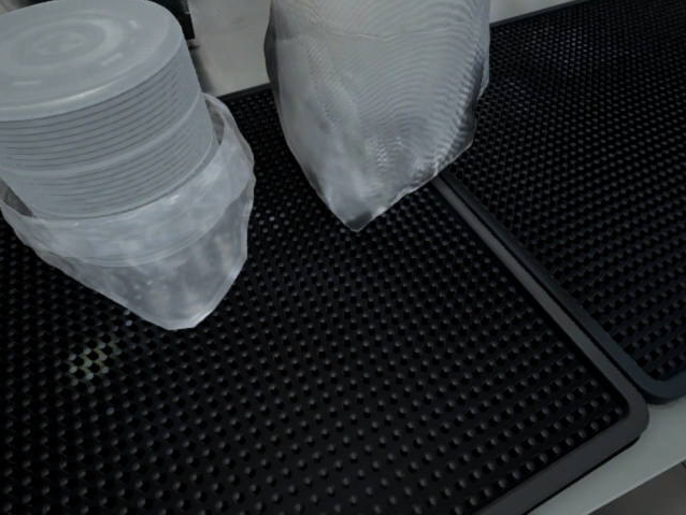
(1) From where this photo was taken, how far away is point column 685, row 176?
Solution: 0.242 meters.
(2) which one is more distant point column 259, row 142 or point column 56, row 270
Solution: Point column 259, row 142 is farther.
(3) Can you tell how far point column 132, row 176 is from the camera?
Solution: 0.173 meters from the camera.
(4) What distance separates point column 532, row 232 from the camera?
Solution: It's 0.220 meters away.
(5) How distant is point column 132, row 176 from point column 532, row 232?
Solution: 0.196 meters or so.
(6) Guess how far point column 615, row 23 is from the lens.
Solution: Its depth is about 0.367 meters.
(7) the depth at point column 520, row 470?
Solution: The camera is 0.156 meters from point column 520, row 470.
